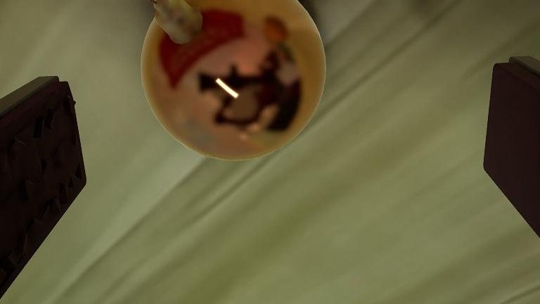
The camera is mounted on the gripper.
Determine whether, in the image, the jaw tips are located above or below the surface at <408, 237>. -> above
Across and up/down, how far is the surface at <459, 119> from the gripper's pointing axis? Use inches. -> 2.1 inches to the right, 0.9 inches down
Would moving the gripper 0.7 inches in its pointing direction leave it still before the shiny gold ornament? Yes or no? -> yes
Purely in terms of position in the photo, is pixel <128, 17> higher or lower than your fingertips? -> higher
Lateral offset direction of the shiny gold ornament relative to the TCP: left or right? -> left
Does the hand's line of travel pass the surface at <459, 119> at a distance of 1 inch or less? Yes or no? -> no
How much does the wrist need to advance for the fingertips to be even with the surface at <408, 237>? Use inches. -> around 3.5 inches
